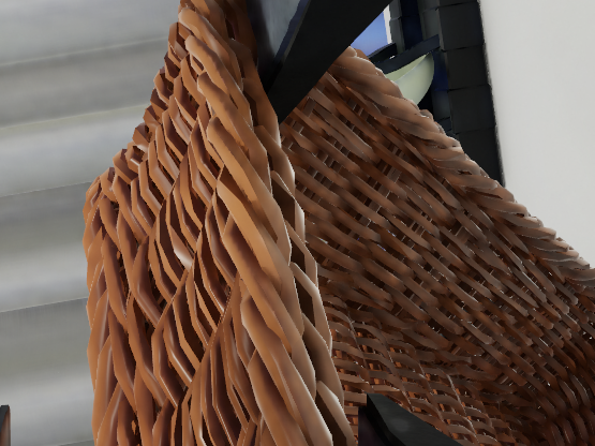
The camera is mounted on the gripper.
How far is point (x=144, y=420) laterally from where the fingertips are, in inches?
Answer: left by 0.3
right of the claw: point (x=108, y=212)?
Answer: no
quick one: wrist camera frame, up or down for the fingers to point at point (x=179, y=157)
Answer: up
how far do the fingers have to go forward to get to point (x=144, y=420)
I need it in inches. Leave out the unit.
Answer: 1.1
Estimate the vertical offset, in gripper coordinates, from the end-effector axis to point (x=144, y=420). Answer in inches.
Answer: down by 0.5
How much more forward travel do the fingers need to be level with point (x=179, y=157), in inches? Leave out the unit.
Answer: 2.2
